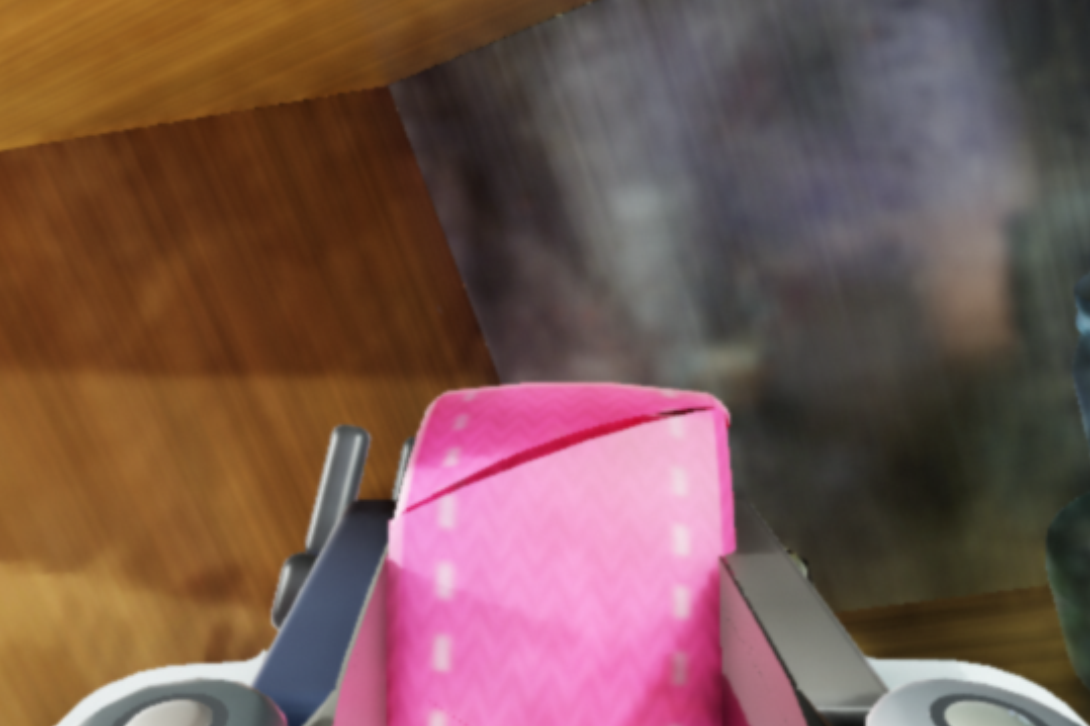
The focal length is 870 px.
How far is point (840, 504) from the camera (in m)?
0.45
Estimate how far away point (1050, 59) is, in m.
0.37
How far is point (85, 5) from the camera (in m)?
0.13
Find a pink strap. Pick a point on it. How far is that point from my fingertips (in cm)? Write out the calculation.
Where the fingertips would meet: at (550, 595), depth ≈ 9.0 cm
Pink strap: at (518, 688), depth ≈ 7.0 cm
Forward = object depth − fingertip depth = 7.0 − 9.0 = -2.0 cm
Right of the fingertips ≈ -0.3 cm
Down from the fingertips ≈ 0.1 cm
Straight-line distance = √(forward² + right² + down²) = √((-2.0)² + (-0.3)² + 0.1²) = 2.0 cm
